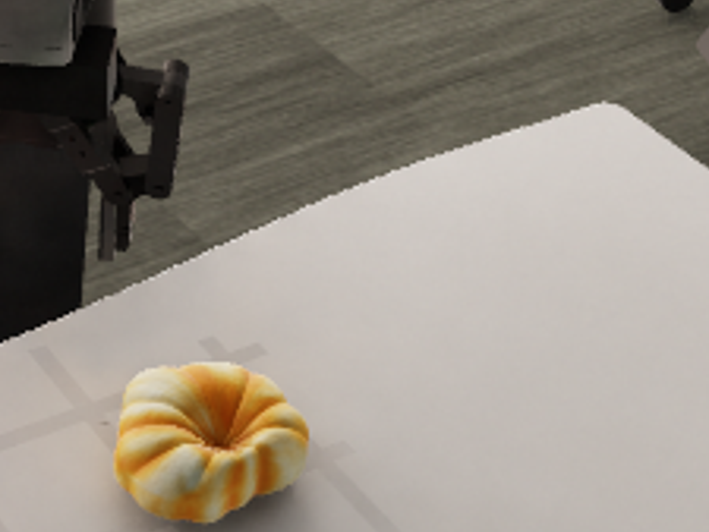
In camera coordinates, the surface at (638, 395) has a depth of 1.13 metres.
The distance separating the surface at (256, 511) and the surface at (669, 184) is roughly 0.44 metres.
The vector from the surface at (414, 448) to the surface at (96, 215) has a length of 1.37 metres.
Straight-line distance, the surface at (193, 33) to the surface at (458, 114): 0.39 metres.
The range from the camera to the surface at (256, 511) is 1.00 metres.
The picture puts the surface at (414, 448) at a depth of 1.06 metres.
